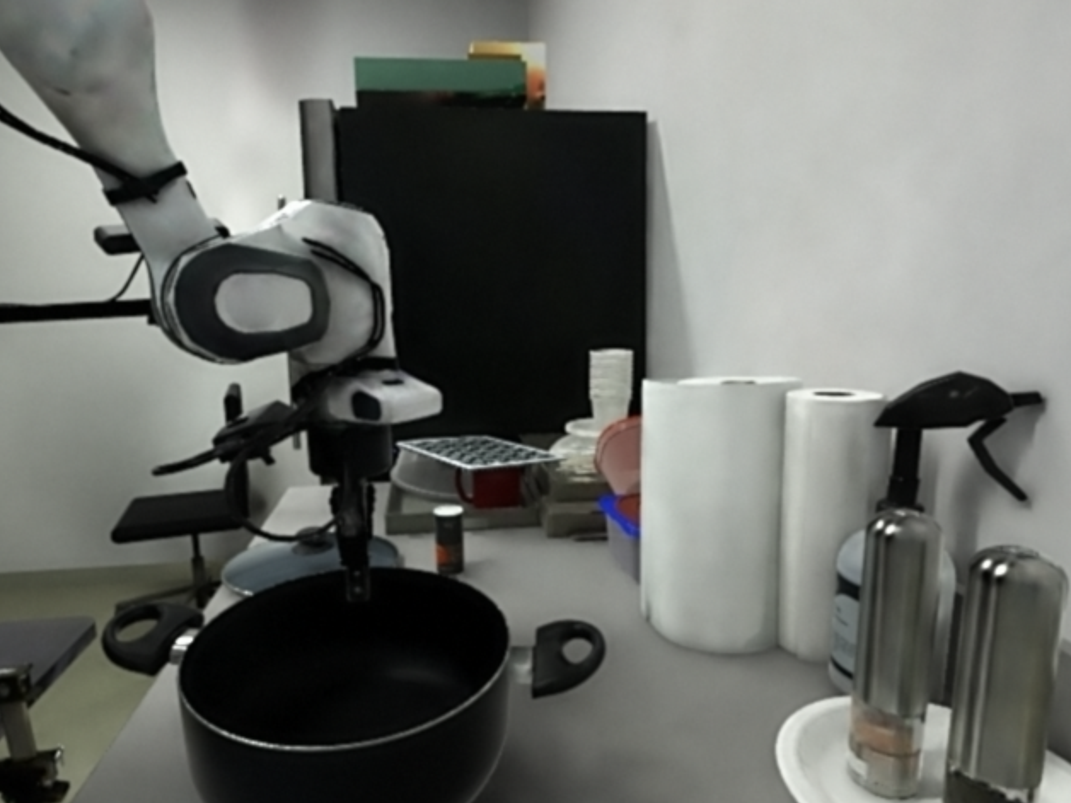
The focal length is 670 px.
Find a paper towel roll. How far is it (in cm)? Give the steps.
Position in the image: (688, 514)
Opposite edges: (714, 651), (723, 376)
Size in the image = sqrt((723 - 714)^2 + (651 - 376)^2) = 275 px
Actual size ≈ 29.6 cm
Distance = focal length * actual size / size in the image = 670 * 29.6 / 275 = 72.1 cm
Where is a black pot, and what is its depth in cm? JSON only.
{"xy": [348, 699], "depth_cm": 60.4}
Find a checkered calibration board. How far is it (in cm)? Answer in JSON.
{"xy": [478, 454], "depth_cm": 120.4}
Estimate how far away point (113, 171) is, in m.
0.53
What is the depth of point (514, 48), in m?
1.82
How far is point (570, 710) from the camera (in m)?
0.63
